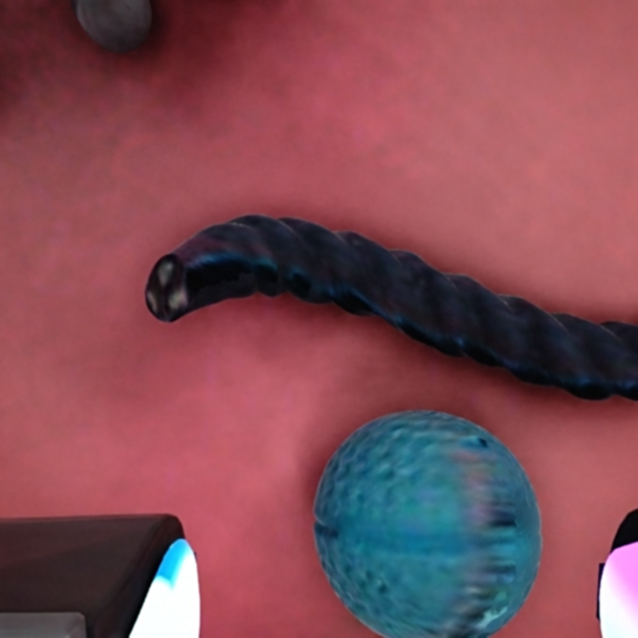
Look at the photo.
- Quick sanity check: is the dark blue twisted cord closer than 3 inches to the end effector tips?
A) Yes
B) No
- A
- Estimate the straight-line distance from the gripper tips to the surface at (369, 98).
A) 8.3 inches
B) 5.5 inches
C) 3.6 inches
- C
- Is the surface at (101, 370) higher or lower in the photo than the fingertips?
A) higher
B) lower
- A
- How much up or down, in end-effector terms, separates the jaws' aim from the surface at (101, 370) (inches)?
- Up by 0.6 inches.
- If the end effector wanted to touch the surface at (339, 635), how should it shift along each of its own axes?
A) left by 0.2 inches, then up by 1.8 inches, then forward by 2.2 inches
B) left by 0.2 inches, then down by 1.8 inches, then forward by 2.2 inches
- B
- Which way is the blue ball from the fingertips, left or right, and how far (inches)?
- Right by 0.1 inches.
